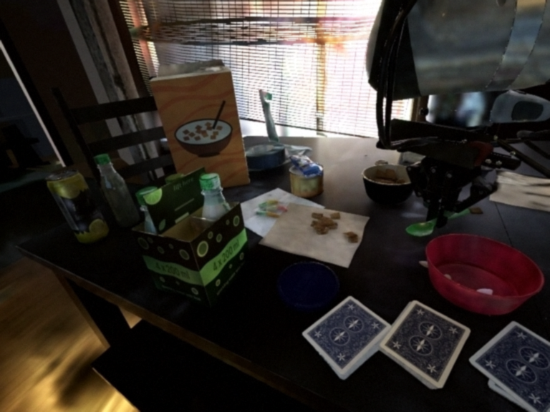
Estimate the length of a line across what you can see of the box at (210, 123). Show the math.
Real span ~ 19.1 cm
Edge pixels: (164, 131), (239, 119)
Span in the image = sqrt((239 - 164)**2 + (131 - 119)**2) = 76 px
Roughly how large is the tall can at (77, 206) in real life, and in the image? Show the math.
Real span ~ 15.6 cm
Edge pixels: (60, 171), (95, 241)
Span in the image = sqrt((95 - 60)**2 + (241 - 171)**2) = 78 px
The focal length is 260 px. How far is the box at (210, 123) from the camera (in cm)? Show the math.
Distance = focal length * real span / span in the image = 260 * 19.1 / 76 = 65.3 cm
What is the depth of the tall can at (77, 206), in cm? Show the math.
Distance = focal length * real span / span in the image = 260 * 15.6 / 78 = 52.0 cm
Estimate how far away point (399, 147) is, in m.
0.313
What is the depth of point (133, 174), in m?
1.181
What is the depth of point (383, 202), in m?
0.540
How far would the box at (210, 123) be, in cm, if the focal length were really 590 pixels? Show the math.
Distance = focal length * real span / span in the image = 590 * 19.1 / 76 = 148.3 cm
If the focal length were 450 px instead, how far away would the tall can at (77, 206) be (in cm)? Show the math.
Distance = focal length * real span / span in the image = 450 * 15.6 / 78 = 90.0 cm
